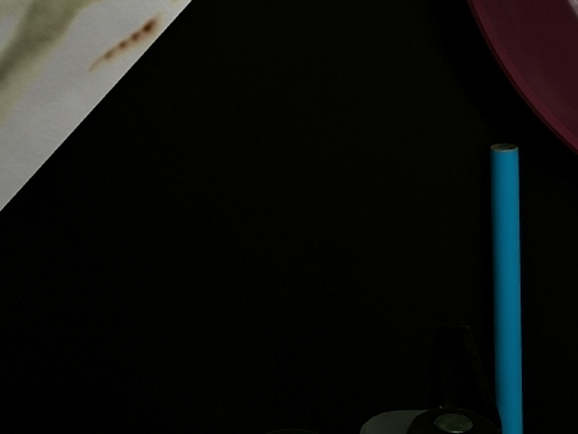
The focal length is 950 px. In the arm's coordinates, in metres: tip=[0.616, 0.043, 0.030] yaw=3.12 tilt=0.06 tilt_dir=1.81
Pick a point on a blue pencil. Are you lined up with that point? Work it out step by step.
Blue pencil: at (511, 314)
Spot straight below the gripper: (464, 213)
Gap right in the picture ≈ 0.013 m
Gap up in the picture ≈ -0.026 m
Picture right, in the arm's axes = (cos(yaw), sin(yaw)) = (cos(3.12), sin(3.12)) = (-1.000, 0.022)
Picture up, in the arm's axes = (-sin(yaw), cos(yaw)) = (-0.022, -1.000)
Move = gap right × picture right + gap up × picture up = 0.013 × (-1.000, 0.022) + (-0.026) × (-0.022, -1.000) = (-0.012, 0.026) m
New position = tip + move = (0.616, 0.043) + (-0.012, 0.026) = (0.604, 0.069) m
Distance to move = √((-0.012)² + 0.026²) = 0.029 m
Lined up (within 0.02 m)? 0.029 ≥ 0.02, so no
